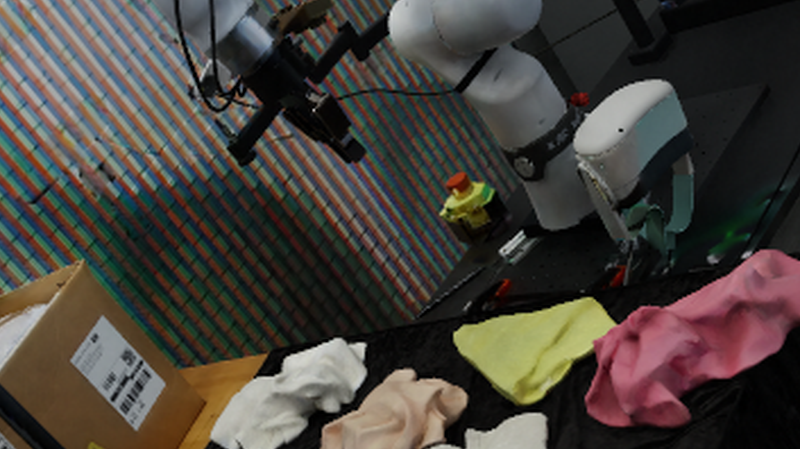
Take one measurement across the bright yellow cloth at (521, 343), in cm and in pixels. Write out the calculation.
Physical size ≈ 14.9 cm
Edge pixels: (485, 378), (568, 301)
Apparent size = √((568 − 485)² + (378 − 301)²) = 113 px
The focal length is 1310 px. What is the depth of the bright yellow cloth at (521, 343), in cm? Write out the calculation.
Depth = focal length × physical size / apparent size = 1310 × 14.9 / 113 = 172.7 cm
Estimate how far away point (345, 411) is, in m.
1.836
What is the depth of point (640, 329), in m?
1.419
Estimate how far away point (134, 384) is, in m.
2.033
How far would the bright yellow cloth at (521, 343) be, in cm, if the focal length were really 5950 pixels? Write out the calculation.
Depth = focal length × physical size / apparent size = 5950 × 14.9 / 113 = 784.6 cm
